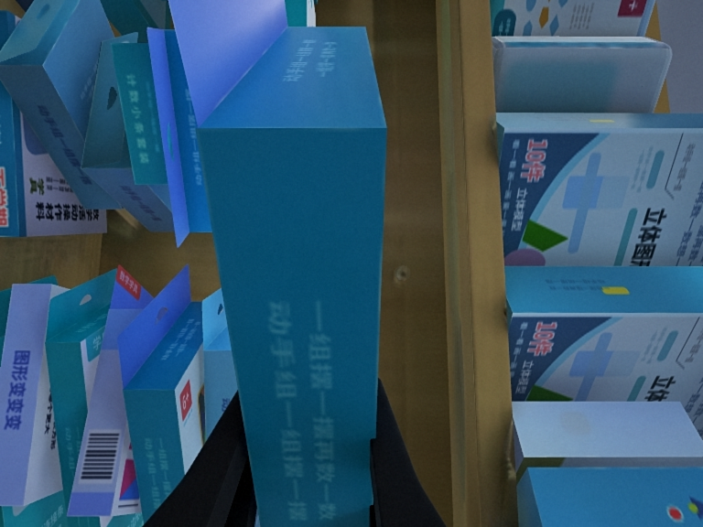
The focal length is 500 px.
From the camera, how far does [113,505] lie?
9.92 inches

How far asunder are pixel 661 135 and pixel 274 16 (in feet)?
1.02

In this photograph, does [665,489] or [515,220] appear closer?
[665,489]

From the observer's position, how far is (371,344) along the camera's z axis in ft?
0.29

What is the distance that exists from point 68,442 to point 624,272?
376mm

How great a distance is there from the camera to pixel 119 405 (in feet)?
0.89

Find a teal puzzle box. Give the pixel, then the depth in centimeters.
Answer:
(308, 312), 8.4 centimeters

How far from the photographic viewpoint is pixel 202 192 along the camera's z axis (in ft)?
0.99

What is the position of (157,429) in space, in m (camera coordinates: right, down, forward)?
(-0.099, 0.085, 0.259)

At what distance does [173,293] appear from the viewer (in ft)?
1.05

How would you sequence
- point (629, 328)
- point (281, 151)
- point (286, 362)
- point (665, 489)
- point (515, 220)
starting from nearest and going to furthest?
1. point (281, 151)
2. point (286, 362)
3. point (665, 489)
4. point (629, 328)
5. point (515, 220)

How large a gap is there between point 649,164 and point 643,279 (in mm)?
81

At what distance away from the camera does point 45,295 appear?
28.0 cm

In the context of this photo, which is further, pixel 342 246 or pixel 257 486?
pixel 257 486

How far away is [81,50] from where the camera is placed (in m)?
0.28

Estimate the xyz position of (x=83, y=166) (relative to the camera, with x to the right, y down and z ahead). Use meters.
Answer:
(-0.149, -0.054, 0.281)

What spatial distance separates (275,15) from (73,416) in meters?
0.24

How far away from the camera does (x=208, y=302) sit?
29.9 centimetres
